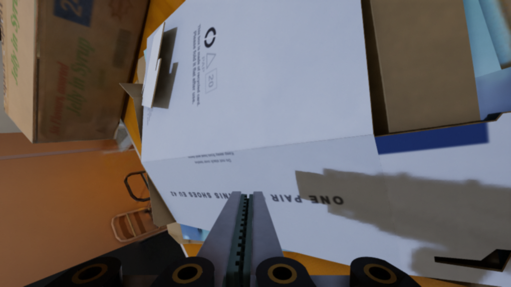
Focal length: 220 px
What is the remaining forward travel for the fingers to reach point 383,151, in centimetres? 1.4
What left/right and up/down correction puts point 302,106 dead ahead of the jaws, in centimetres? right: 3.7, up: 5.8
To aim straight at point 384,186, how far up or down in the gripper's frame should the gripper travel, in centimetres? up: 0.9
Left or right of the claw is point 383,151? right
How far in the gripper's pointing direction does point 384,186 lie beyond the fingertips, in centimetres? 2.0
Should you shift left or right to be lined up with point 384,186? right
Robot self-check: advance 3 centimeters in gripper direction; still short of point 302,106? True or false? true
